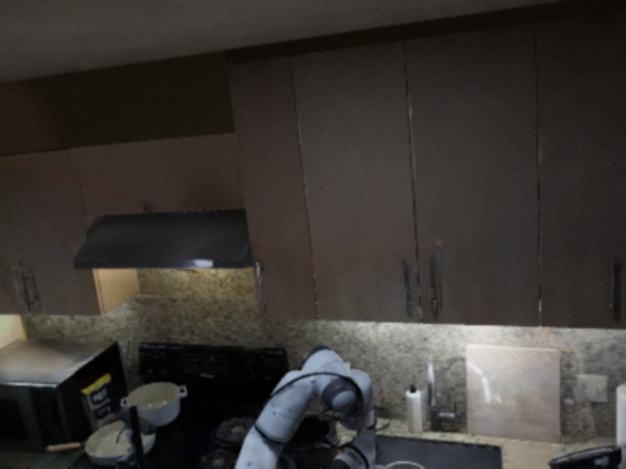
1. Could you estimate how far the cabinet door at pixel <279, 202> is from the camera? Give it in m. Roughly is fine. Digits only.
2.2
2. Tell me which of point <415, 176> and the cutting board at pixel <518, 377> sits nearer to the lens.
point <415, 176>
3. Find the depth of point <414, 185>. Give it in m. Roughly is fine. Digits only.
2.0
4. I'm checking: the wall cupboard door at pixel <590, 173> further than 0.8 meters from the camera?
yes
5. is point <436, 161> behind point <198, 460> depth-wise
no
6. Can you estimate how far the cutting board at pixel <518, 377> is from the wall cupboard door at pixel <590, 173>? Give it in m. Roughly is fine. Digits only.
0.9
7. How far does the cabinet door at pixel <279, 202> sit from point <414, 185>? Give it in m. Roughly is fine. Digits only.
0.5
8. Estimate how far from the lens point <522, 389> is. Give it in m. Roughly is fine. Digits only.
2.3
